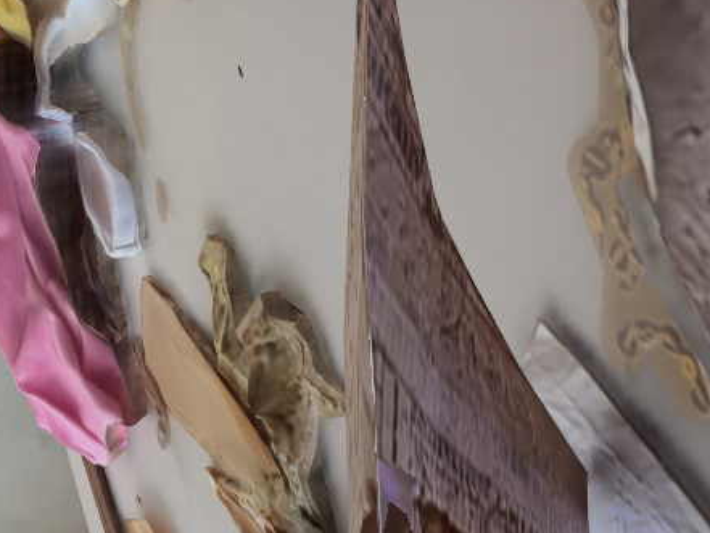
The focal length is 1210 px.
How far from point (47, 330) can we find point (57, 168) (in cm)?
9.5

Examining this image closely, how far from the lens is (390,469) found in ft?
0.33

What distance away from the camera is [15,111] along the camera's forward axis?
59.8 centimetres

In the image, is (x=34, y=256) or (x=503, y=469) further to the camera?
(x=34, y=256)

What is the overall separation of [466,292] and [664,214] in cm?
5.9

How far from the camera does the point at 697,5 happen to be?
0.776ft

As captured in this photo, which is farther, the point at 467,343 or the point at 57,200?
the point at 57,200

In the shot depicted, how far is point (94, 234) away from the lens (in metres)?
0.62

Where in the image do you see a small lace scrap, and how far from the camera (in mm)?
(279, 385), 457 mm

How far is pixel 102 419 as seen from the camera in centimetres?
65.8

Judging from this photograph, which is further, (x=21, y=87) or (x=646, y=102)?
(x=21, y=87)

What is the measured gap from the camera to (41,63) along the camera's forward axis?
0.59 m

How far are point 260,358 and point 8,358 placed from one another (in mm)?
271

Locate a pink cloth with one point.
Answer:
[26, 274]

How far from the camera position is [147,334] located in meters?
0.59

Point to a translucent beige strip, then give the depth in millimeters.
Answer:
[635, 313], 278 millimeters

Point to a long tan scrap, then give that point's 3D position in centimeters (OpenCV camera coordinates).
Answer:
(232, 422), at (-5.3, 6.7, 51.9)

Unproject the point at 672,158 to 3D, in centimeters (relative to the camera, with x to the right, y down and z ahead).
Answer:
(6.7, -2.3, 25.2)

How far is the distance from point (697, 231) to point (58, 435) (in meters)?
0.53

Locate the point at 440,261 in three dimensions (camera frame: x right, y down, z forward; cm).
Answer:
(1.5, -0.1, 21.3)

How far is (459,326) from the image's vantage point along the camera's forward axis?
0.723ft
